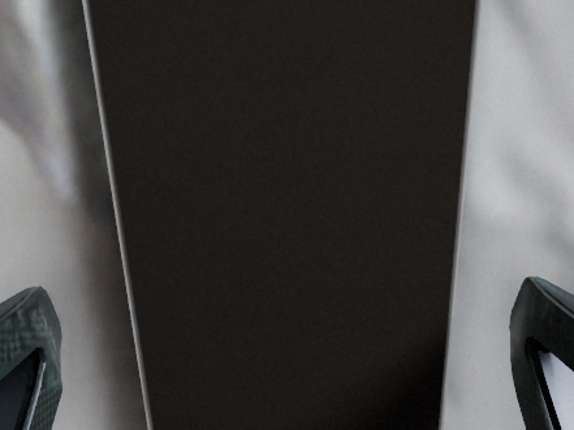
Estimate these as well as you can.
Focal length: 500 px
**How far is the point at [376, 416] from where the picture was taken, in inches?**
Looks like 4.5 in.

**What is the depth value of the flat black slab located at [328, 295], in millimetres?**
Depth: 106 mm.

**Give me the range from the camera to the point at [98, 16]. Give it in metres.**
Close to 0.092 m.

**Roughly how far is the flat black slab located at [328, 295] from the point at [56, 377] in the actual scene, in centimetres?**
~5.7 cm

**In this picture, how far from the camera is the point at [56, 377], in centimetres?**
Somewhere near 9.9 cm.

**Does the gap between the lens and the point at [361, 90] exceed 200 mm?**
no

